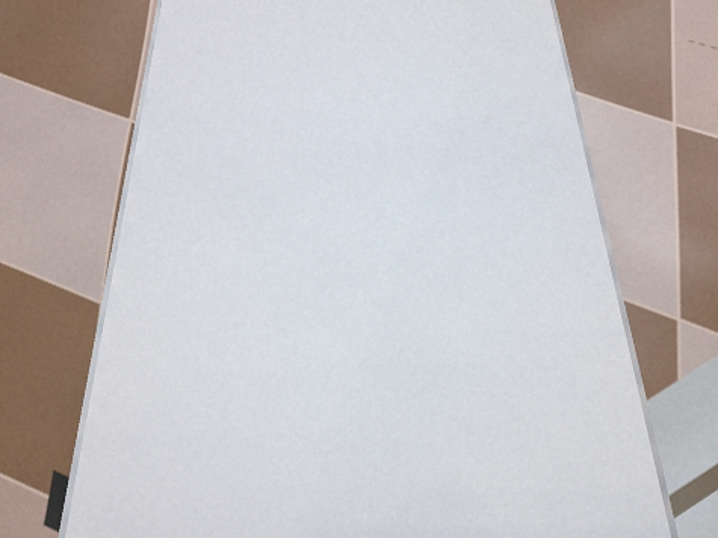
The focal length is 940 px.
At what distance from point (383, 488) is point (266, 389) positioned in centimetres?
1.3

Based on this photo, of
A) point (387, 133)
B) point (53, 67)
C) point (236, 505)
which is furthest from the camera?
point (53, 67)

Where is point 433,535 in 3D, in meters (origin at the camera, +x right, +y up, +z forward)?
(0.006, -0.020, 0.071)

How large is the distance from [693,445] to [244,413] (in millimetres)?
171

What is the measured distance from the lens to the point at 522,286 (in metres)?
0.09

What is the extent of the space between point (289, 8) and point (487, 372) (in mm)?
53

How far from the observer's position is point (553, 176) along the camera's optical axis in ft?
0.30

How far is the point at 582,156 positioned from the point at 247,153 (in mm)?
34

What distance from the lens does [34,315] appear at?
254 mm

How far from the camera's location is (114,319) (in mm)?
84

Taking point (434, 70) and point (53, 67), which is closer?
point (434, 70)

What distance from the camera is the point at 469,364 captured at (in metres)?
0.08

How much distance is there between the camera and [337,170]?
94 mm

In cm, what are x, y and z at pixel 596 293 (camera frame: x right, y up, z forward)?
(2.1, -0.2, 8.4)

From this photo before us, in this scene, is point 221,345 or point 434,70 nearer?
point 221,345

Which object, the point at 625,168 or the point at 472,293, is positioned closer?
the point at 472,293

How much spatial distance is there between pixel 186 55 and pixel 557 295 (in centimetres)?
5.0

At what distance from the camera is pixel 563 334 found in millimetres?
82

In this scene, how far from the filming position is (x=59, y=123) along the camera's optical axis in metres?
0.27

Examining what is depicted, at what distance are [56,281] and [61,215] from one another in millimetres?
19

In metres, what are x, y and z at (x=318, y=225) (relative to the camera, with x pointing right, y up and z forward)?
(-0.004, 0.004, 0.089)

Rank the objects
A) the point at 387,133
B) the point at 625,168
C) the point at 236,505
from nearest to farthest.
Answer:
the point at 236,505, the point at 387,133, the point at 625,168

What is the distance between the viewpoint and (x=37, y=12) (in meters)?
0.28
